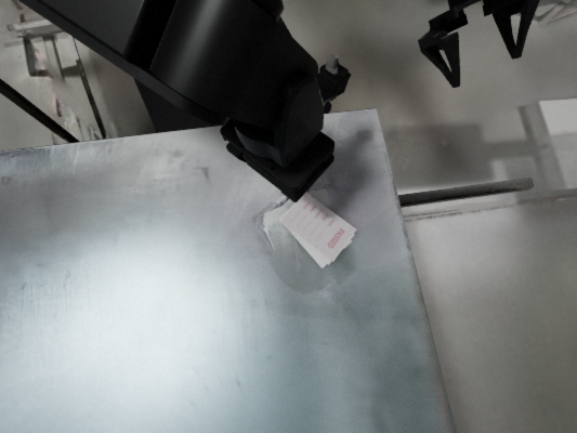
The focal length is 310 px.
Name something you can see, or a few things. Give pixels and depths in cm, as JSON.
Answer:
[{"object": "paper label", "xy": [323, 233], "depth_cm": 44.0}]

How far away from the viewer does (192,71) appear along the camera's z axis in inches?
6.52

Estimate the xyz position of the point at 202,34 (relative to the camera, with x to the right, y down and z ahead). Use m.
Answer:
(-0.042, -0.091, 0.159)

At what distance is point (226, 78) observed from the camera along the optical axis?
170 millimetres

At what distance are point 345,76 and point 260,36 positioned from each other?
0.18 meters

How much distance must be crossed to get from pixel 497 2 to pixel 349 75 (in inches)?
10.26

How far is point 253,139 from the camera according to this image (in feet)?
0.85

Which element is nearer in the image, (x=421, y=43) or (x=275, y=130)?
(x=275, y=130)

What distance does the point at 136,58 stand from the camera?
0.18 m

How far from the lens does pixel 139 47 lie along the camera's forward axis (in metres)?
0.17

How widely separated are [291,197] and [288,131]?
0.302ft

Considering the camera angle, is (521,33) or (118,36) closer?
(118,36)

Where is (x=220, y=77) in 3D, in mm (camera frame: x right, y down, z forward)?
(-36, -74, 169)

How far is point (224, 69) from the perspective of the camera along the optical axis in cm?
16.7

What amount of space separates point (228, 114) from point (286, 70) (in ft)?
0.17

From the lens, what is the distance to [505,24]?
0.46m

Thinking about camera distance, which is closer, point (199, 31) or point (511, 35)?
point (199, 31)

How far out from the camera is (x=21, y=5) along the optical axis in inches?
59.61
